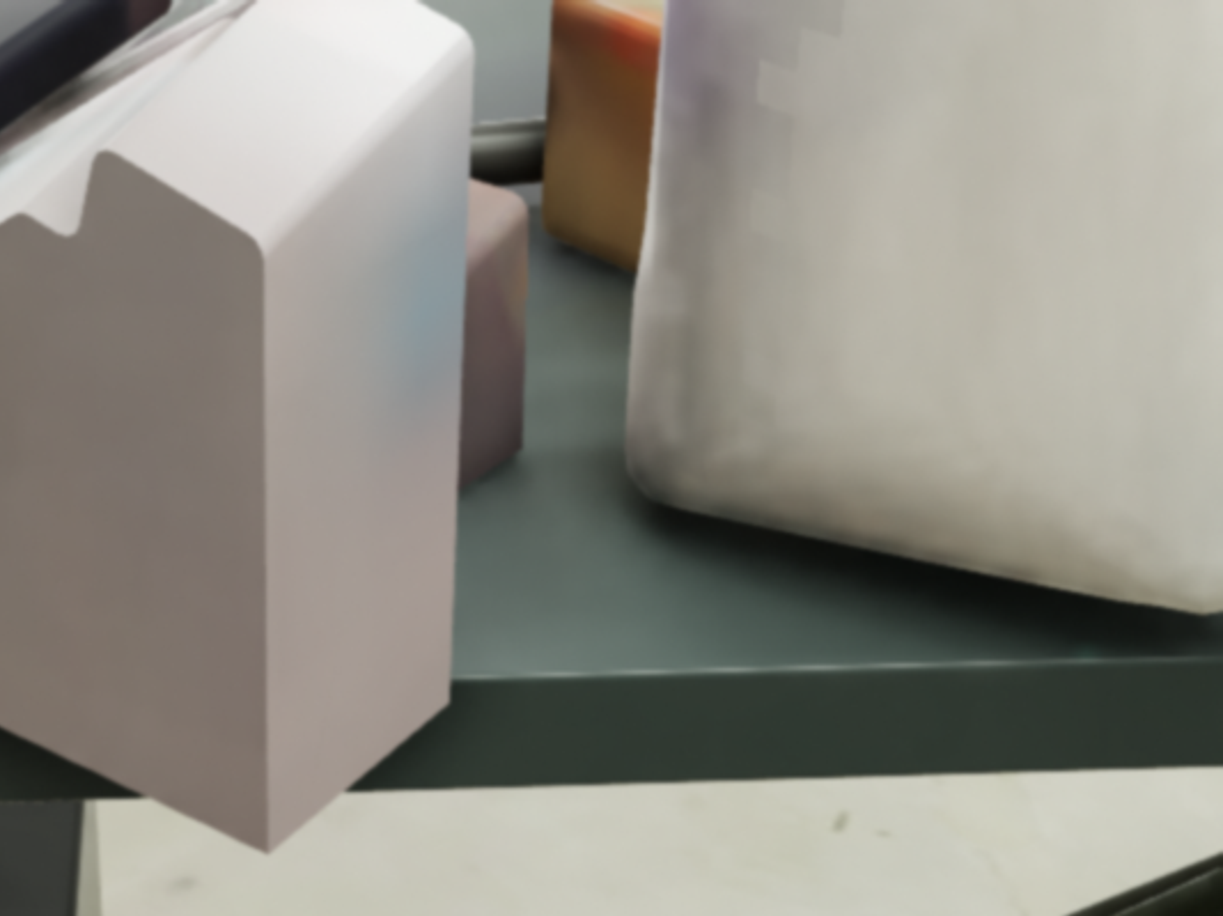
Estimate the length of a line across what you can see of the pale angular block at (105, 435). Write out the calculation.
True span: about 9.6 cm
Edge pixels: (93, 771), (120, 55)
Span in pixels = sqrt((120 - 93)^2 + (771 - 55)^2) = 717 px
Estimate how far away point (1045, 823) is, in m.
1.719
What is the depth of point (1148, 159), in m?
0.336
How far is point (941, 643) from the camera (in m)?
0.380
